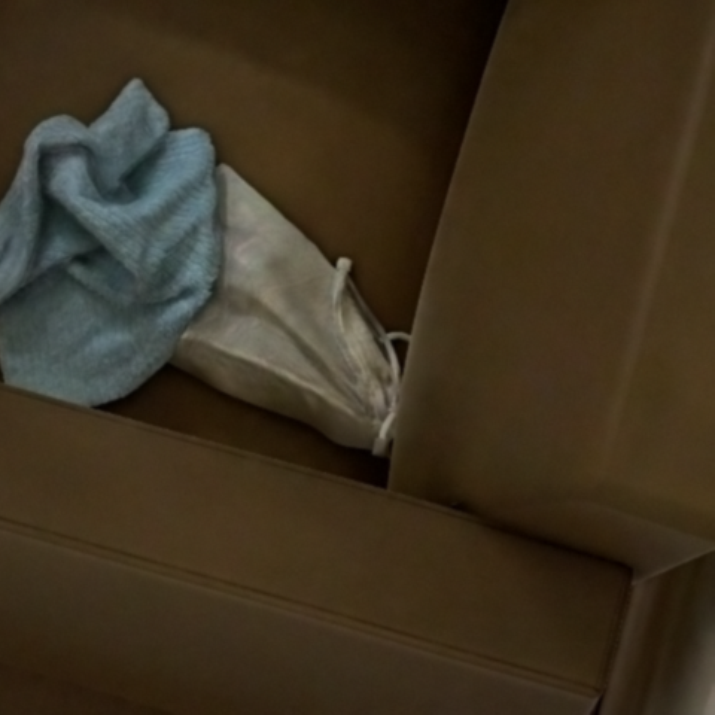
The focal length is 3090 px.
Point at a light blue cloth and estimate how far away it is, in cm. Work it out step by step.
Location: (125, 201)
Edge pixels: (4, 197), (208, 300)
Size in pixels = sqrt((208 - 4)**2 + (300 - 197)**2) = 229 px
Real size ~ 18.1 cm
Depth = focal length * real size / size in pixels = 3090 * 18.1 / 229 = 244.2 cm
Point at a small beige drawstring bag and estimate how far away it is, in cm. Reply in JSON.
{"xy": [289, 329], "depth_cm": 241.0}
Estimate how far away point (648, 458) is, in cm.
203.3
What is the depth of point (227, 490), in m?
2.178
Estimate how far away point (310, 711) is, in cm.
252.1
